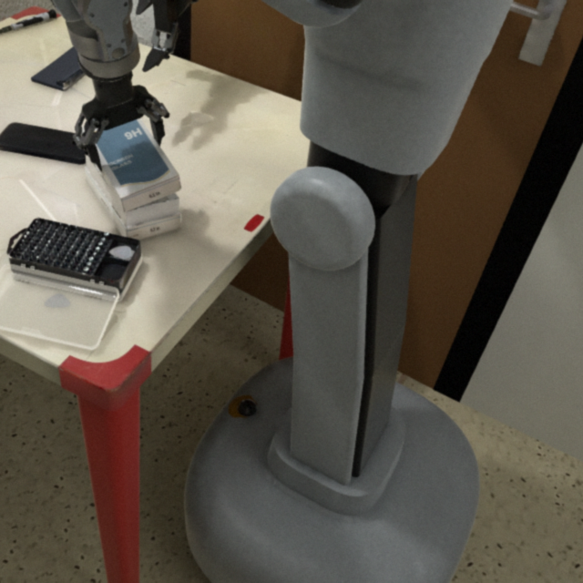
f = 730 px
Operator: From where this photo was taken, how far away is the black phone case at (x=41, y=141)? In metres, please. Tell me briefly.
Robot: Around 1.213 m.
Operator: the black screwdriver bit case at (x=48, y=301) how wide
In metres, please. Answer in a sentence.
Robot: I'd put it at 0.166 m.
Operator: Range to the black screwdriver bit case at (x=48, y=301)? In metres, please. Tell me briefly.
Robot: Close to 0.962 m.
